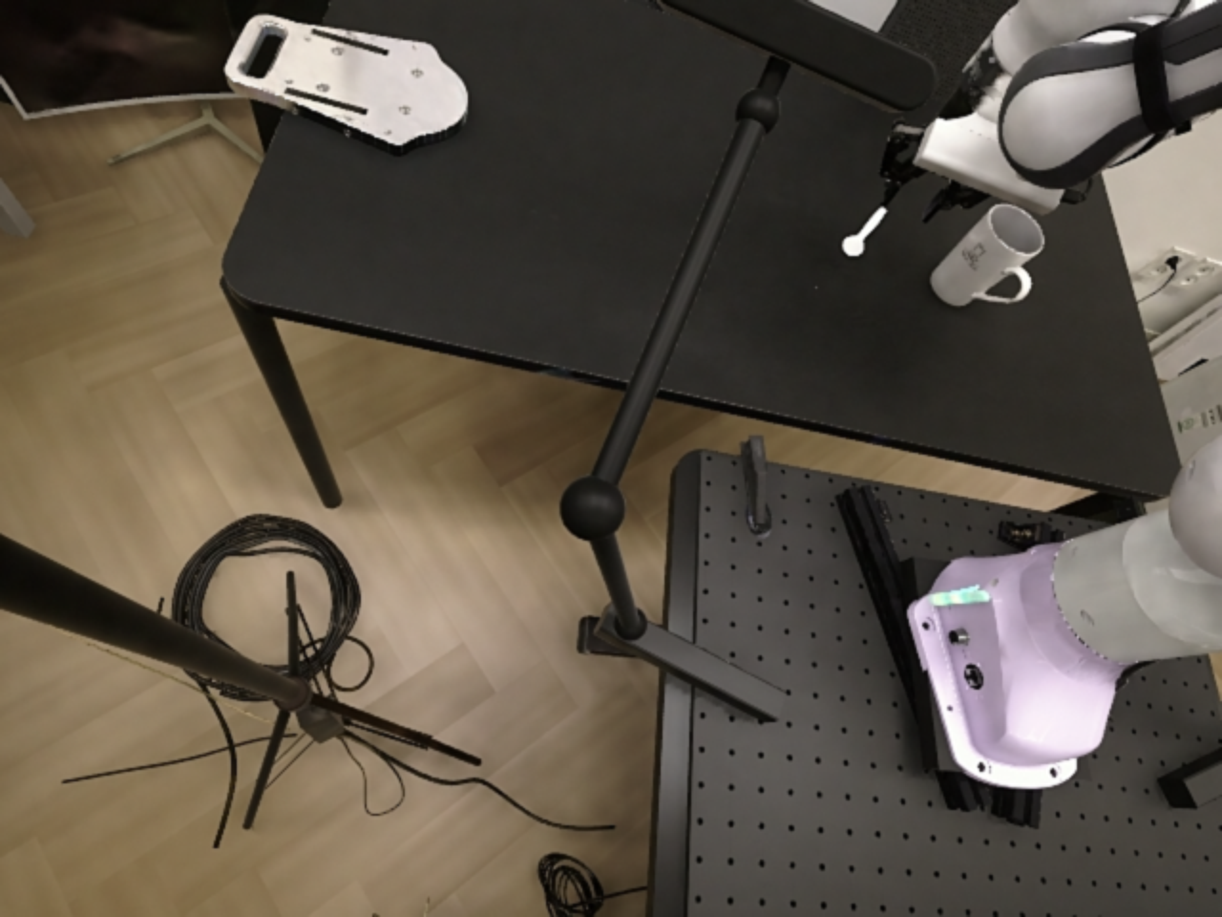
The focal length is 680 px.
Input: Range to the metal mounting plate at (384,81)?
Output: 878 millimeters
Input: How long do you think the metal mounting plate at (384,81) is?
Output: 293 millimeters
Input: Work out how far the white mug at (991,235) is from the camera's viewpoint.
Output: 889 millimeters
